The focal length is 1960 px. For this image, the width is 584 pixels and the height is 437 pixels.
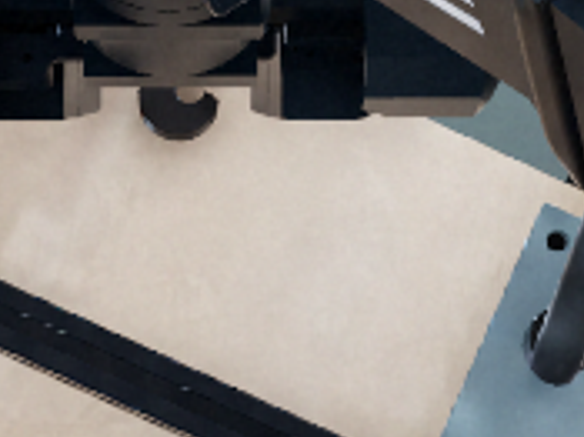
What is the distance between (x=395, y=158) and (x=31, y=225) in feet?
0.405

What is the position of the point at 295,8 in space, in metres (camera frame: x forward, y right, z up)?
(0.558, 0.001, 0.060)

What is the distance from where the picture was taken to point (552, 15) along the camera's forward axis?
9.68 inches

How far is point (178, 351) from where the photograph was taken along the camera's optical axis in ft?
2.105

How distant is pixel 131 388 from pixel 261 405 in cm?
4.1

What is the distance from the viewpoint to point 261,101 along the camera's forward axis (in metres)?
0.614

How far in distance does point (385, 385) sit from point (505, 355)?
0.044 m

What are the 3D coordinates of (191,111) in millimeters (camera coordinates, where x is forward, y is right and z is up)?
(649, -33, 35)

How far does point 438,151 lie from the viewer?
66.1cm

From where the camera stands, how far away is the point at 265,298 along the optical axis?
64.7 centimetres

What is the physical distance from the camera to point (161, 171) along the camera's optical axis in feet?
2.149

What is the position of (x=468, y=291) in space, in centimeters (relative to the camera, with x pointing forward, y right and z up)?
(65.1, 5.9, -2.4)

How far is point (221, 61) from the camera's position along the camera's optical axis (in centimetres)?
54.2

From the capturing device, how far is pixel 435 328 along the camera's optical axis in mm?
648

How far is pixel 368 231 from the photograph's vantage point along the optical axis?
2.146ft
